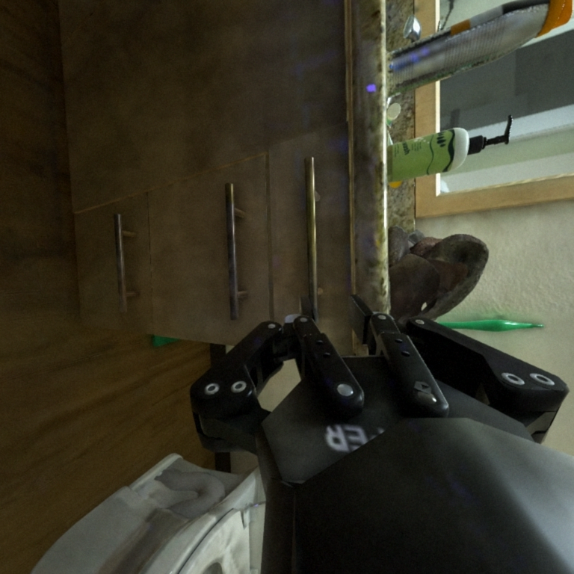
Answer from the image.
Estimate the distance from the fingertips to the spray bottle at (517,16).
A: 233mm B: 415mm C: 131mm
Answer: B
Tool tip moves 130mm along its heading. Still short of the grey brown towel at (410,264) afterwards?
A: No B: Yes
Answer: B
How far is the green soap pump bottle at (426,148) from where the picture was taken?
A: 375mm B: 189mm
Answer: A
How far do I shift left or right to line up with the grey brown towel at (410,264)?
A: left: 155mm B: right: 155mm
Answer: B
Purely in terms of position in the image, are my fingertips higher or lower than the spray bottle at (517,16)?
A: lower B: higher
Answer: A
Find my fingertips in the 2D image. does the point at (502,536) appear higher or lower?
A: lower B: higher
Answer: A
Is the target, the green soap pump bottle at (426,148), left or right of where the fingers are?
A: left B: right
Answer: B
